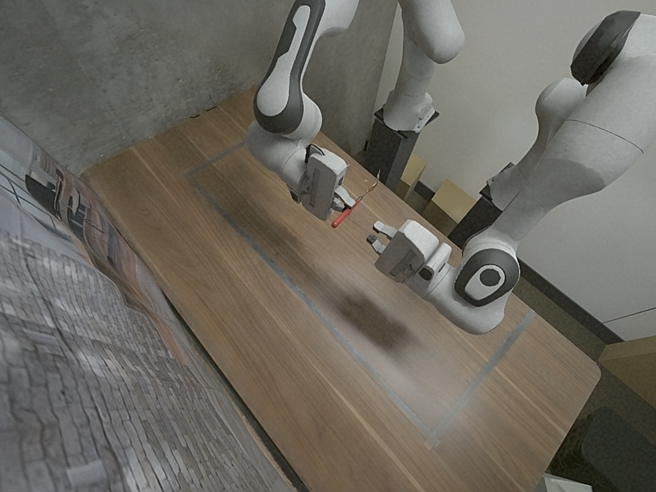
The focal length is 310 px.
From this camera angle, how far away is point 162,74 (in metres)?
0.973

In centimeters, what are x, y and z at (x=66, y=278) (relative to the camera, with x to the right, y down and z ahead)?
(-34.2, 4.2, 40.3)

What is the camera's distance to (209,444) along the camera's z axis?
19.41 inches

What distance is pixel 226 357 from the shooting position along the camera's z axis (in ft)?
2.529

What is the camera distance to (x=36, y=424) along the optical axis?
0.724 ft

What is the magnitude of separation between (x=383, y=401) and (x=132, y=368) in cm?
56.5

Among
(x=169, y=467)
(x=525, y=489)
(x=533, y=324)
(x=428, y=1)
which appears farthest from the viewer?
(x=533, y=324)

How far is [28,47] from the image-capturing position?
2.390 ft

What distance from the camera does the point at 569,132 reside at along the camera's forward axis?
1.490ft

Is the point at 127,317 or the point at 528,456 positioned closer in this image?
the point at 127,317

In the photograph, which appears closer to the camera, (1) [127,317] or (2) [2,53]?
(1) [127,317]

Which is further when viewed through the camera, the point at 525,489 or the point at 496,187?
the point at 496,187

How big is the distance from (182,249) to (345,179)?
1.844 ft

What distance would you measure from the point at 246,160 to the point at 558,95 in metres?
0.906

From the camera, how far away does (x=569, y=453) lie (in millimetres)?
1304

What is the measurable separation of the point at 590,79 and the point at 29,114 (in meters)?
1.263

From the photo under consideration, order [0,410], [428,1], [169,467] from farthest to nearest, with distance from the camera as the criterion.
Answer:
[428,1], [169,467], [0,410]

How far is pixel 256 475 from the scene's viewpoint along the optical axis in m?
0.582

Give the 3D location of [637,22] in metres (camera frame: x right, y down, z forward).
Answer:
(0.452, -0.327, 0.449)

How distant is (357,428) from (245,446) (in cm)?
25.6

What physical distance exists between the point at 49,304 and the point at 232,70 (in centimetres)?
106.0

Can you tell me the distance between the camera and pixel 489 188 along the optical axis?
1.069 m

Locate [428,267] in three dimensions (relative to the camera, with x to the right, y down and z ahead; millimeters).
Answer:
(180, 38, 547)
